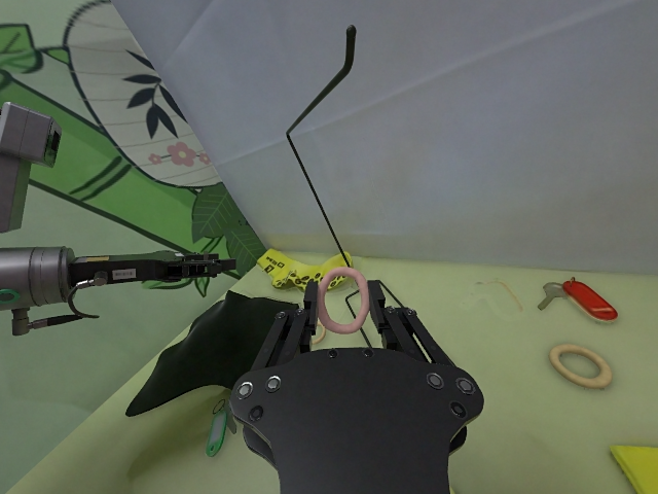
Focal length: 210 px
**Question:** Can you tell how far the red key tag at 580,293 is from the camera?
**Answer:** Roughly 243 mm

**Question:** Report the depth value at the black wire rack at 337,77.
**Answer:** Roughly 120 mm

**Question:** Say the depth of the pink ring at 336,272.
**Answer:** Roughly 143 mm

